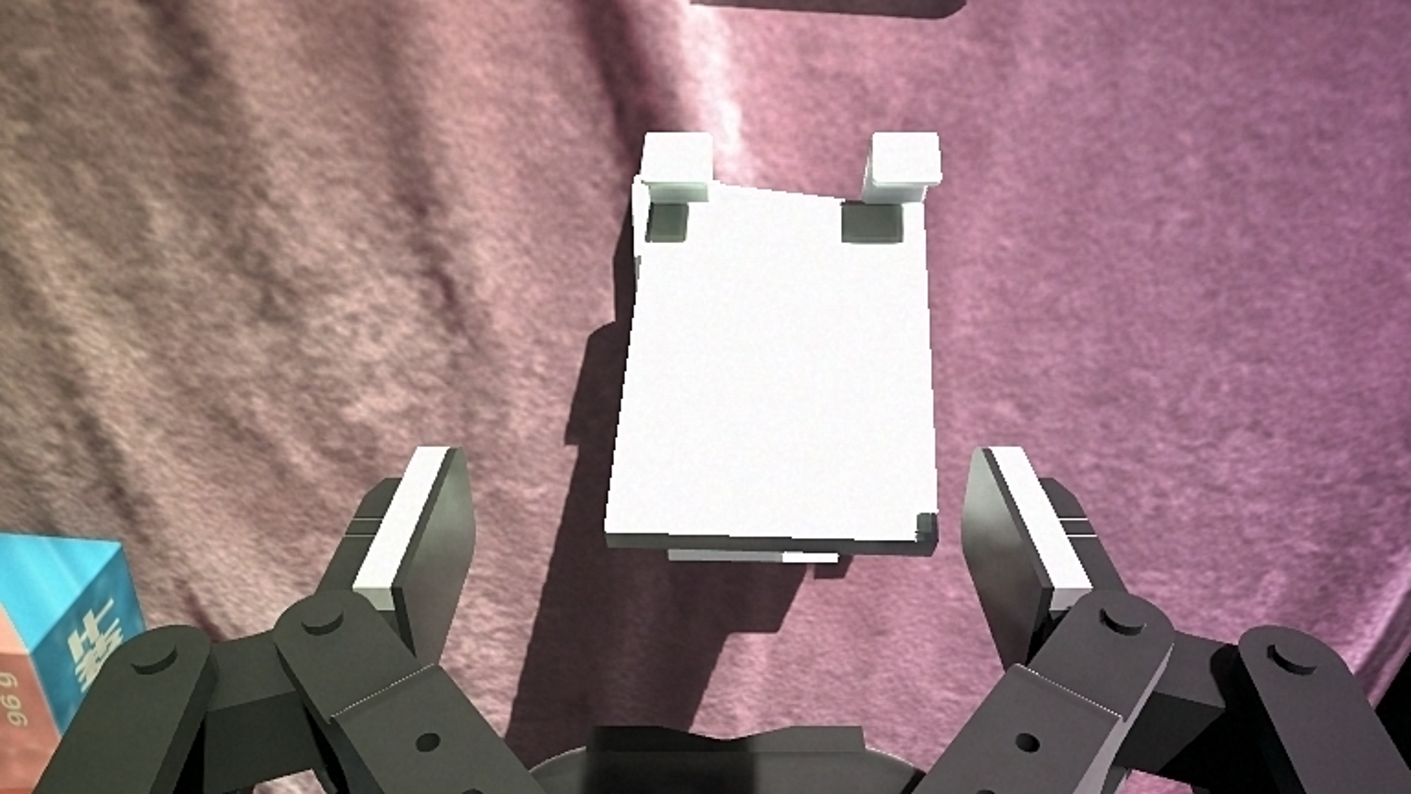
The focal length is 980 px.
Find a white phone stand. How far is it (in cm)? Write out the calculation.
Pixel: (757, 287)
Edges: (630, 346), (929, 347)
Size in the image = √((929 − 630)² + (347 − 346)²) = 299 px
Real size ≈ 6.1 cm
Distance from the camera = focal length × real size ÷ size in the image = 980 × 6.1 ÷ 299 = 20.0 cm
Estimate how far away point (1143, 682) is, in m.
0.114
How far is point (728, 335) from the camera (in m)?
0.201
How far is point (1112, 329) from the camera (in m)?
0.252
